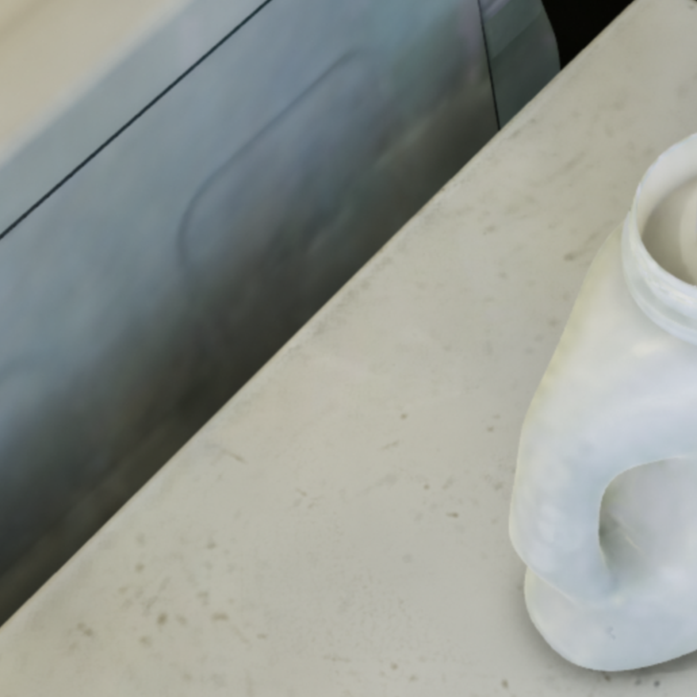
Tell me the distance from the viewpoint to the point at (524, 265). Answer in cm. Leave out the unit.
105.5
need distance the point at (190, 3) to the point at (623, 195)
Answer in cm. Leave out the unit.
18.7
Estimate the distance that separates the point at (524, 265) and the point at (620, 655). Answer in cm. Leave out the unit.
18.6
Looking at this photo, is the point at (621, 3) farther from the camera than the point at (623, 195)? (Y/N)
Y
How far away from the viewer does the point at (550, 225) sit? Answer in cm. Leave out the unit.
106.4
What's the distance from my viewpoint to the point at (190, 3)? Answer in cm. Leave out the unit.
105.3
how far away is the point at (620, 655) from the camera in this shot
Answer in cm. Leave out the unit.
93.6
